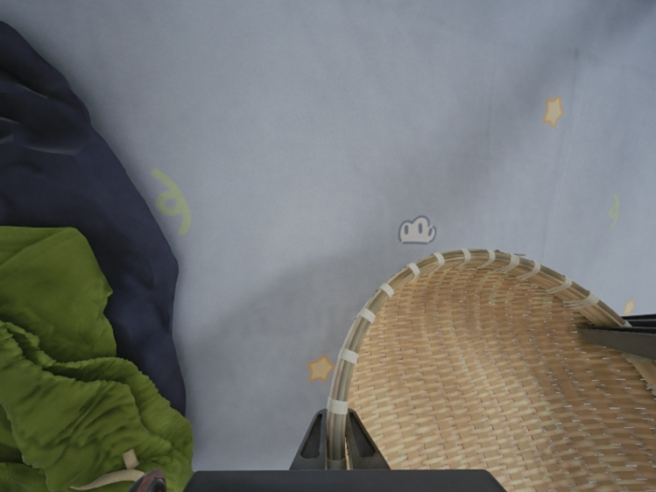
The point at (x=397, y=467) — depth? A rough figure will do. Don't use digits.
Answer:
nineteen centimetres
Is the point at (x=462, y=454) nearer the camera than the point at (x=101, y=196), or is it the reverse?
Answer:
the point at (x=101, y=196)
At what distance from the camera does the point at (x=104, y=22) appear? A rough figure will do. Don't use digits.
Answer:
seventeen centimetres
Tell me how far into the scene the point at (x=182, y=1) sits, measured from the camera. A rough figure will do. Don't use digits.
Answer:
eighteen centimetres
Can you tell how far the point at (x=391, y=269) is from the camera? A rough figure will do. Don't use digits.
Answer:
twenty-nine centimetres
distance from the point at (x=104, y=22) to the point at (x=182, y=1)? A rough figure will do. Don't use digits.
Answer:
six centimetres
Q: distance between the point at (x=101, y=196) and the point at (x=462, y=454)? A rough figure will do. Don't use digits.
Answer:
thirty-three centimetres
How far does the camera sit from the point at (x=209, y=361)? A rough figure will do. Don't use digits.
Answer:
twenty-five centimetres
